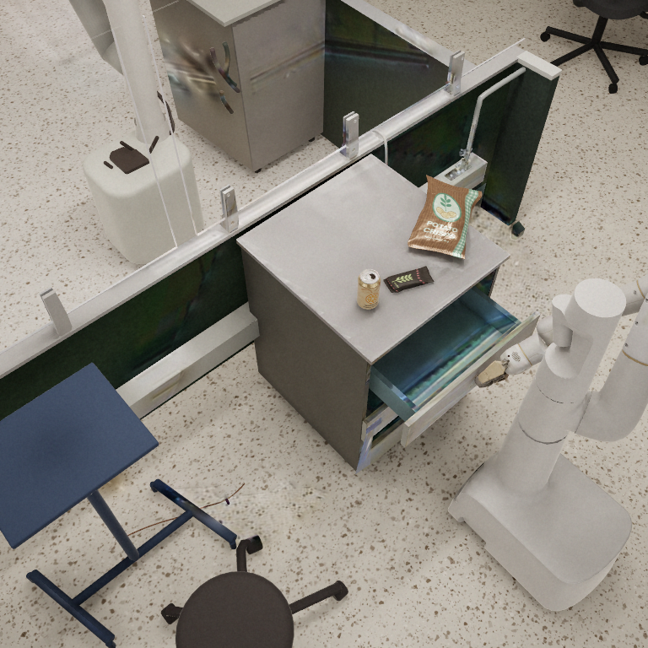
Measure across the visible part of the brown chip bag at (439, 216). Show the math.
Physical size: about 15.8 cm
Endpoints: (421, 211), (469, 225)
Apparent size = sqrt((469 - 421)^2 + (225 - 211)^2) = 50 px
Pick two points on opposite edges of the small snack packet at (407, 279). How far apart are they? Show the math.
Physical size: about 13.9 cm
Endpoints: (387, 286), (429, 273)
Apparent size = sqrt((429 - 387)^2 + (286 - 273)^2) = 44 px
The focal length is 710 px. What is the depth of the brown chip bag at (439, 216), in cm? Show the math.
Distance from the camera = focal length * physical size / apparent size = 710 * 15.8 / 50 = 224.4 cm
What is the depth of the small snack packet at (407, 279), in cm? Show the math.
Distance from the camera = focal length * physical size / apparent size = 710 * 13.9 / 44 = 224.3 cm
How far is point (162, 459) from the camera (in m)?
2.74
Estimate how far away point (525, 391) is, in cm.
291.7
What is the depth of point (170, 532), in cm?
251.9
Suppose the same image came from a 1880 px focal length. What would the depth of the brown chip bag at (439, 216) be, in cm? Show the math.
Distance from the camera = focal length * physical size / apparent size = 1880 * 15.8 / 50 = 594.1 cm
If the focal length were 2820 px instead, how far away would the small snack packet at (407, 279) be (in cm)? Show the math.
Distance from the camera = focal length * physical size / apparent size = 2820 * 13.9 / 44 = 890.9 cm
